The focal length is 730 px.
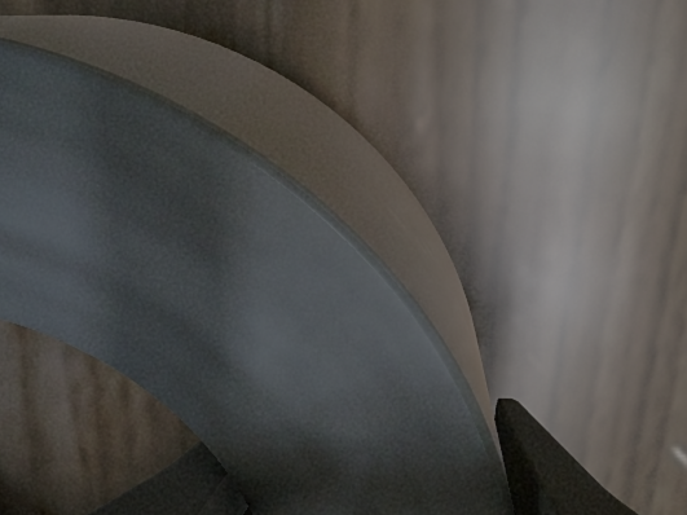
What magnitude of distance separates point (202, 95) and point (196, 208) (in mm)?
14

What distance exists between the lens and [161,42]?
9.8cm

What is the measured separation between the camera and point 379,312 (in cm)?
7.6

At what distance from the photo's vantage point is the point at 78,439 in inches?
6.15

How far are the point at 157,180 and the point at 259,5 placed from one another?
6.3cm

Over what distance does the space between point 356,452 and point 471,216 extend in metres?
0.064

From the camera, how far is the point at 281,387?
79 mm

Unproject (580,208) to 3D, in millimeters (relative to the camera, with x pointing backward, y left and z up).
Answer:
(-132, -43, 9)

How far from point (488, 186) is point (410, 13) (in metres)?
0.033

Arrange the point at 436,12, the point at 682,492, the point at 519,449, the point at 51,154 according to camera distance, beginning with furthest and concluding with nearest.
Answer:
the point at 682,492 → the point at 436,12 → the point at 519,449 → the point at 51,154

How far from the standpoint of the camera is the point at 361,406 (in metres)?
0.079

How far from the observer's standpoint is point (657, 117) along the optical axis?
0.412 feet

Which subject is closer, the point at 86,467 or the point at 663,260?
the point at 663,260

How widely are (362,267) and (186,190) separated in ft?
0.063

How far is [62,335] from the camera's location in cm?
7.9

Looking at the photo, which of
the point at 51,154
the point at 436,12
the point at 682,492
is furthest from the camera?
the point at 682,492

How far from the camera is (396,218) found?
0.312ft

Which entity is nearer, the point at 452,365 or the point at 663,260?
the point at 452,365

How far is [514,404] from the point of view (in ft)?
0.359

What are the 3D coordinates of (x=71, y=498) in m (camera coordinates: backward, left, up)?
(-0.161, 0.060, -0.053)

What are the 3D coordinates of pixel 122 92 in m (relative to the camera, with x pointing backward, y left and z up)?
(-0.070, 0.021, 0.016)

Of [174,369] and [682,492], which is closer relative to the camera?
[174,369]
